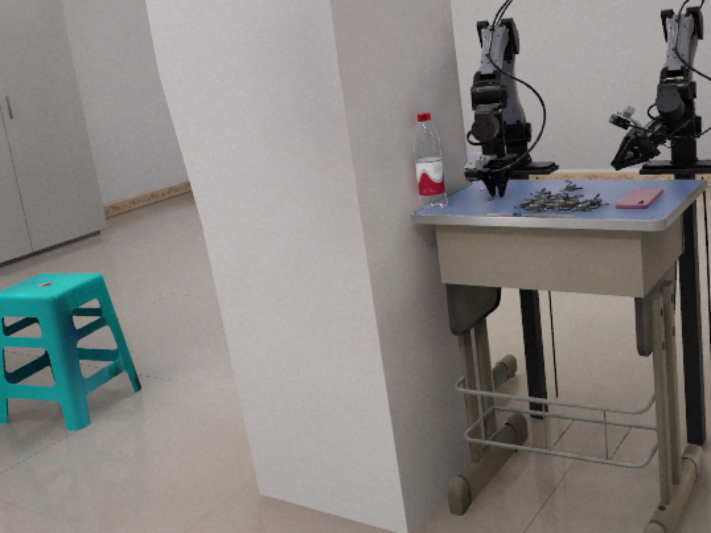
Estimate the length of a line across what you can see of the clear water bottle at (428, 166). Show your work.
Physical size ≈ 20.9 cm
Edges: (423, 121), (434, 208)
Apparent size = √((434 - 423)² + (208 - 121)²) = 88 px
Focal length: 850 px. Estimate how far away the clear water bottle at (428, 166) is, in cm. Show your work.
Distance = focal length × physical size / apparent size = 850 × 20.9 / 88 = 201.9 cm
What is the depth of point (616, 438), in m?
2.408
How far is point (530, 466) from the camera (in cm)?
231.9
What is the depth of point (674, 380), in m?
1.969
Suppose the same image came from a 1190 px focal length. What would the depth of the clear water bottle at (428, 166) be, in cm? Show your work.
Distance = focal length × physical size / apparent size = 1190 × 20.9 / 88 = 282.6 cm
